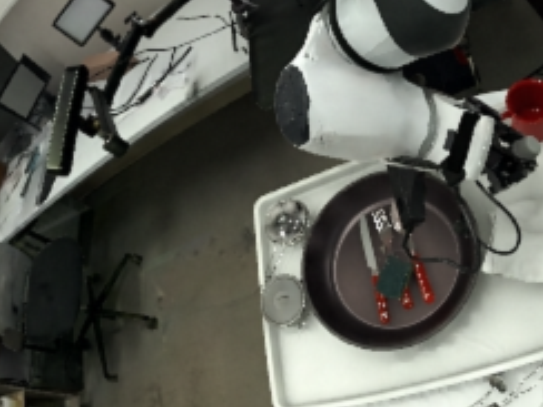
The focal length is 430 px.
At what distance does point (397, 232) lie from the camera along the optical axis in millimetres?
725

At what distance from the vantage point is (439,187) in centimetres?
67.2

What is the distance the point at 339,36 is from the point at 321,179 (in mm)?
504

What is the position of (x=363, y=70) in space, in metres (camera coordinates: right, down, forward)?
(0.083, -0.124, 0.375)

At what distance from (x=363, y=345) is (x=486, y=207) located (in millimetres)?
307

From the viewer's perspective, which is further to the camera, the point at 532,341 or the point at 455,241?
the point at 455,241

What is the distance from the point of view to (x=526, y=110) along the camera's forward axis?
2.177 feet

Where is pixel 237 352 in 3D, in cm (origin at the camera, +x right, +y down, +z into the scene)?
(-15.9, 62.1, 172.4)

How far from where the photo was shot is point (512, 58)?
1.501 meters

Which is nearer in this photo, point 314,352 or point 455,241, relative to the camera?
point 455,241

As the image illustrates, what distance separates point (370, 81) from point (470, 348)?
45.2 centimetres

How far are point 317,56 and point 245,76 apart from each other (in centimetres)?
200.2

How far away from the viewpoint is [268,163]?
6.706ft

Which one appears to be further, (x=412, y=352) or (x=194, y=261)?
(x=194, y=261)

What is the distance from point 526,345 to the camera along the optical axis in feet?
1.736

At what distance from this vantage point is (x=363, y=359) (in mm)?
673

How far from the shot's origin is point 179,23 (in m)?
1.602

